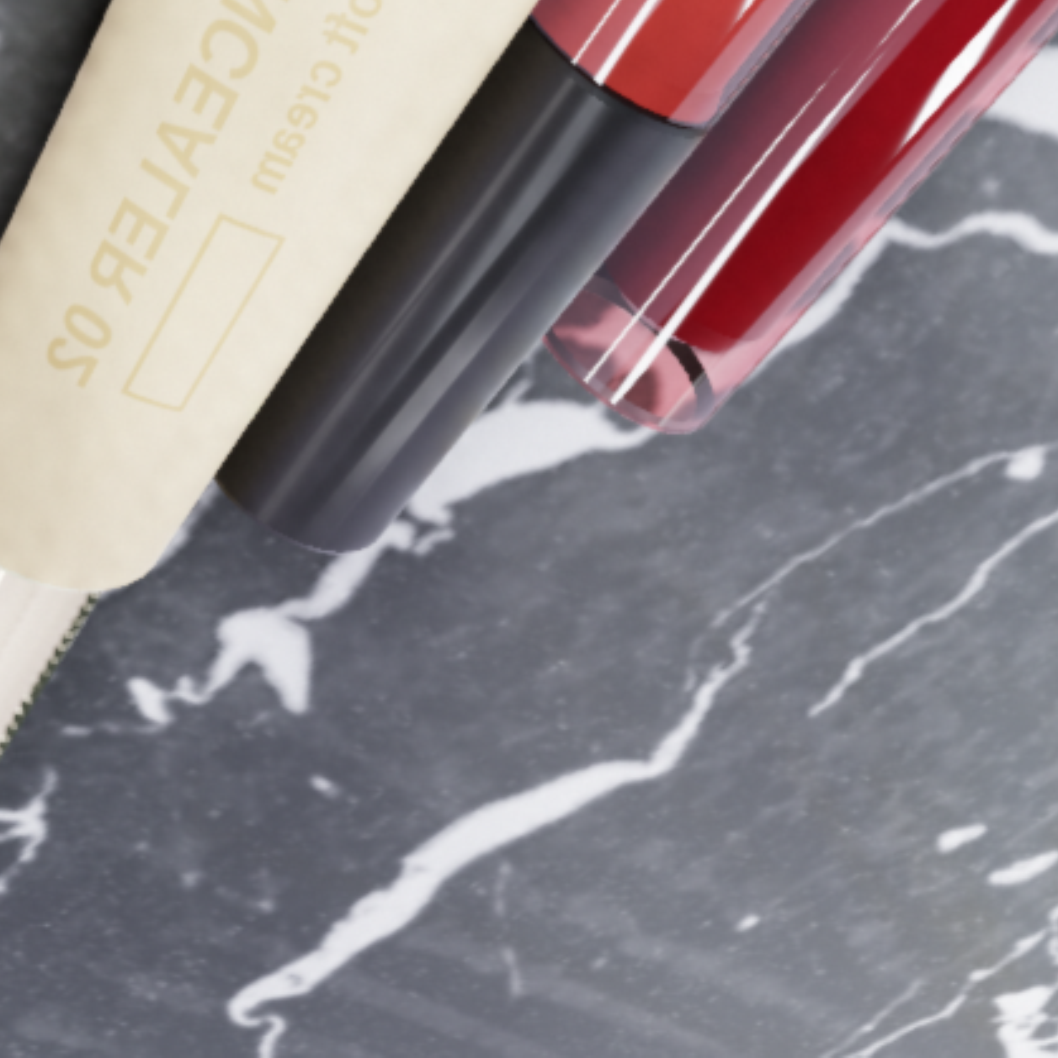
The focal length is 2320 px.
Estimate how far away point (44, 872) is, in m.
0.203
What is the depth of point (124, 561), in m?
0.151
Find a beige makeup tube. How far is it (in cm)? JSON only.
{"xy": [74, 430], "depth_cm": 14.3}
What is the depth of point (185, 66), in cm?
13.1
